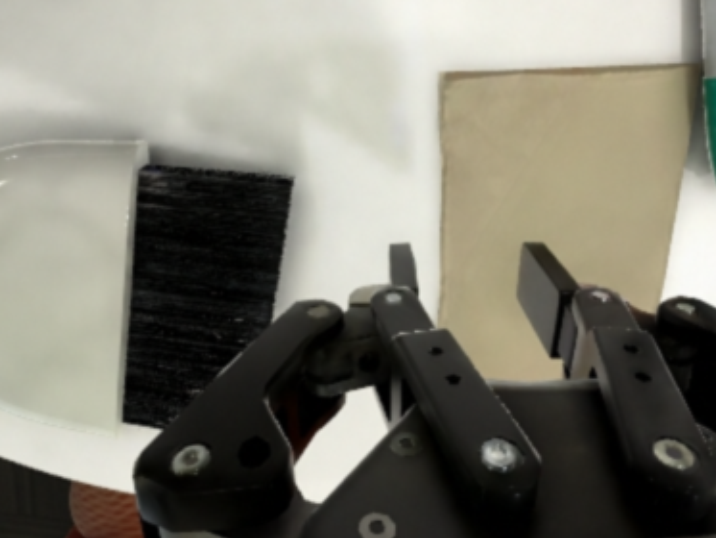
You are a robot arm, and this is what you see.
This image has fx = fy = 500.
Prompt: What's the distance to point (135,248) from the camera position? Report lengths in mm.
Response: 219

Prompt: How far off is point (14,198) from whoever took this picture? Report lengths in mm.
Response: 197

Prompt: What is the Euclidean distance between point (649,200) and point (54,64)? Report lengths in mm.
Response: 262

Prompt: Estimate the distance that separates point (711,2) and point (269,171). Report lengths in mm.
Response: 187

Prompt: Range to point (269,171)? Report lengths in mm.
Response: 222

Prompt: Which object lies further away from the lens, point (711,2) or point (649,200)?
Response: point (649,200)

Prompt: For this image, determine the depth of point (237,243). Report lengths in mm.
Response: 219

